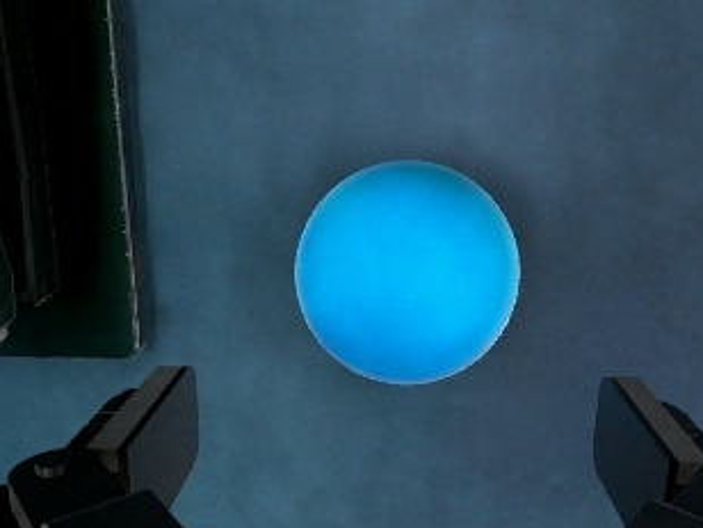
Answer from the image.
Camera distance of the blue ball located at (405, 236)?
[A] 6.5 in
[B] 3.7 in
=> [A]
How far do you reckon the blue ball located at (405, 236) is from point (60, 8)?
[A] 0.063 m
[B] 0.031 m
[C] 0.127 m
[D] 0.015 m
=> [C]
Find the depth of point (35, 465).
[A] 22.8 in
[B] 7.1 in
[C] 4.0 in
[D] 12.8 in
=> [C]
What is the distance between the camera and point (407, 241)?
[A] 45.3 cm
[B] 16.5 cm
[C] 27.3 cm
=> [B]
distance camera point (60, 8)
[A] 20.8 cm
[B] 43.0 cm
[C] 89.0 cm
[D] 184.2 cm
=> [A]
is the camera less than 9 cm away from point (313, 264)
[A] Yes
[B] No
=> [B]
